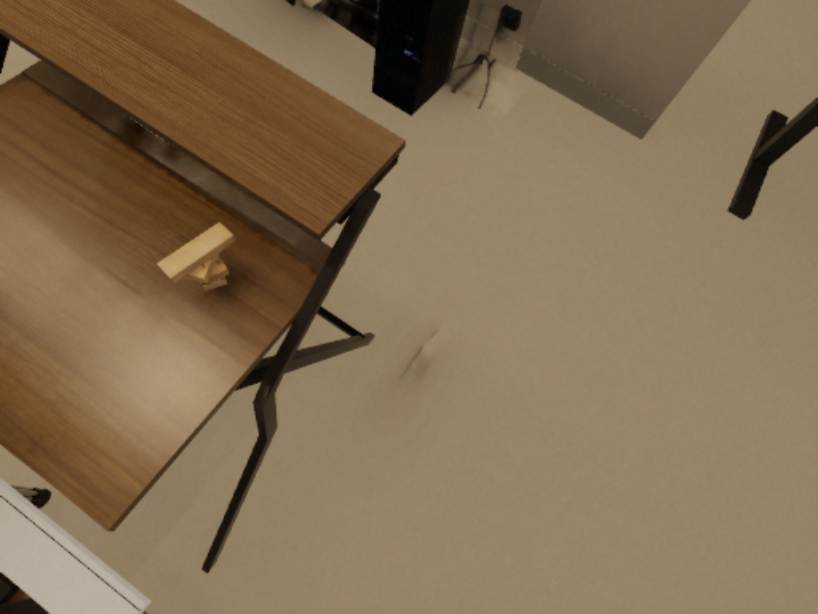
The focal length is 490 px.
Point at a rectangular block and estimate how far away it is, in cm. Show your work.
Position in the image: (178, 258)
Endpoints: (165, 273), (229, 230)
Size in the image = √((229 − 165)² + (273 − 230)²) = 77 px
Real size ≈ 9.5 cm
Depth = focal length × real size / size in the image = 490 × 9.5 / 77 = 60.5 cm
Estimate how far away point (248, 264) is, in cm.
72.7
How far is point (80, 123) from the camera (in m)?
0.79
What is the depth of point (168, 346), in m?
0.66
